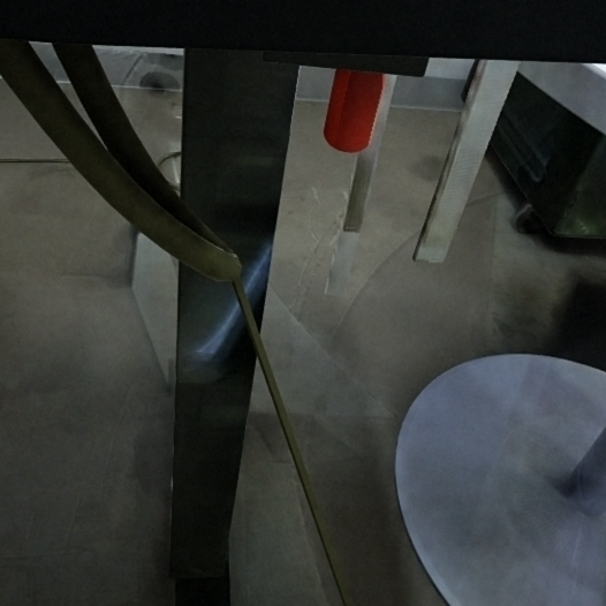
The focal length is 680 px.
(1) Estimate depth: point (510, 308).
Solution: 1.33 m
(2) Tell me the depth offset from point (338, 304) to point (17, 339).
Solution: -0.18 m
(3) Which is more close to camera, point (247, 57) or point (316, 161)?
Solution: point (247, 57)
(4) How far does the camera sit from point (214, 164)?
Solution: 0.40 m
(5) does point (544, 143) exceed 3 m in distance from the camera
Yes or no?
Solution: no
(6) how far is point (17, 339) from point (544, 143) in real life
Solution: 1.12 m
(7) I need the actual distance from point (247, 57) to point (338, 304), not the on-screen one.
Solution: 0.92 m
